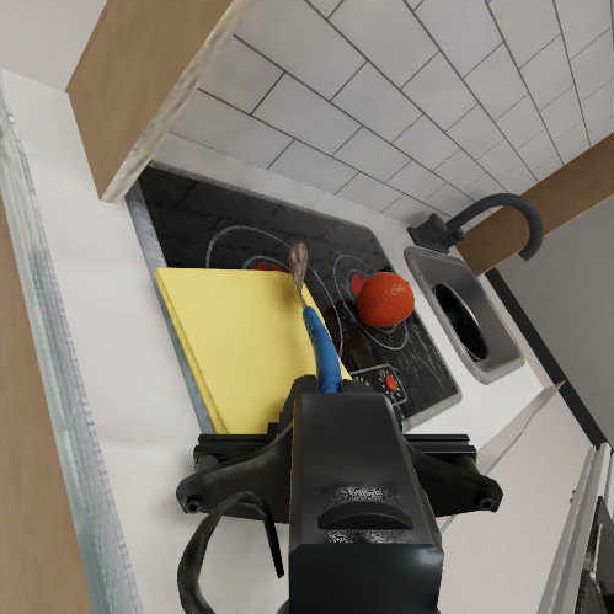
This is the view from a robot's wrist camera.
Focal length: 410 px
Prompt: Estimate how far from the lens the blue handled spoon at [332, 372] is. Don't use digits.
Response: Eighteen centimetres.

Prompt: Between the red strawberry at [385, 292] and the blue handled spoon at [332, 372], how far is it? Don't use digits.
Response: Twelve centimetres.

Prompt: How far is the red strawberry at [385, 292] from where the picture was taken? Don't use digits.
Response: Twenty-nine centimetres.

Prompt: Check: the spot at pixel [553, 166] nearer than 30 centimetres to camera? Yes or no?
Response: No.

Prompt: How far back from the lens is the spot at pixel [257, 219]? Don't use digits.
Response: Twenty-eight centimetres.

